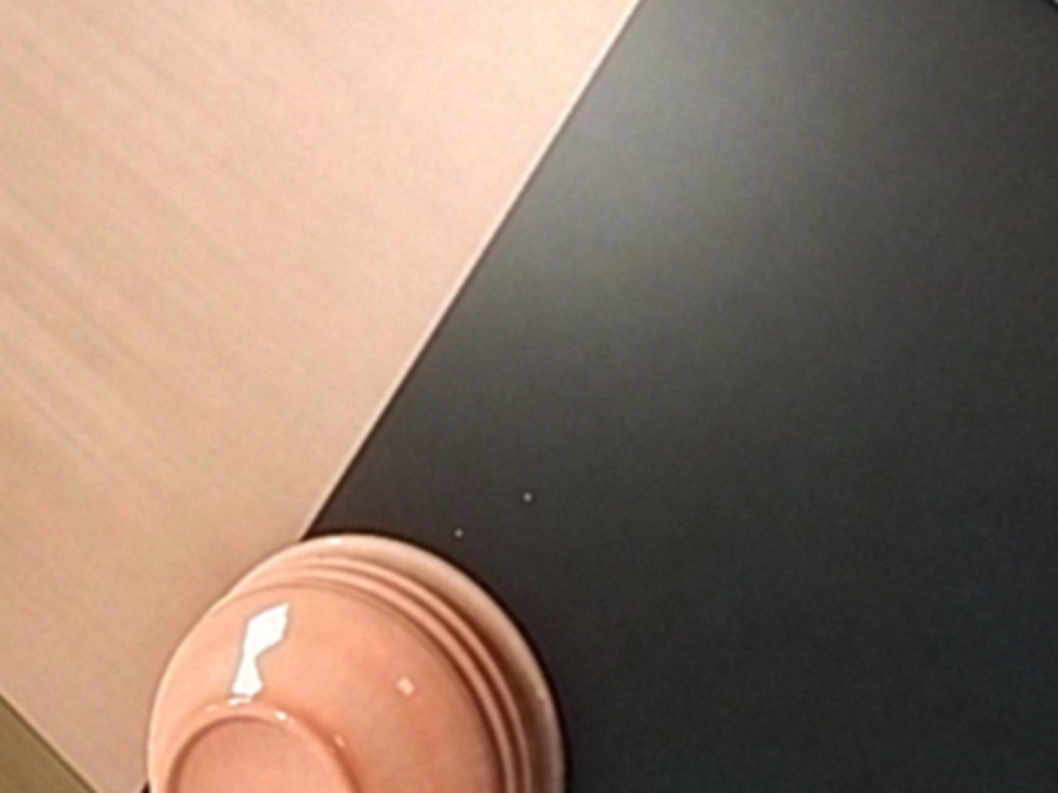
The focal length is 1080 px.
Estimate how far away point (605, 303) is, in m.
0.241
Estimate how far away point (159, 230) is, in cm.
27.8
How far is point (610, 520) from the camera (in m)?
0.244
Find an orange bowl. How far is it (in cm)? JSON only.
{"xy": [263, 780], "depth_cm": 22.7}
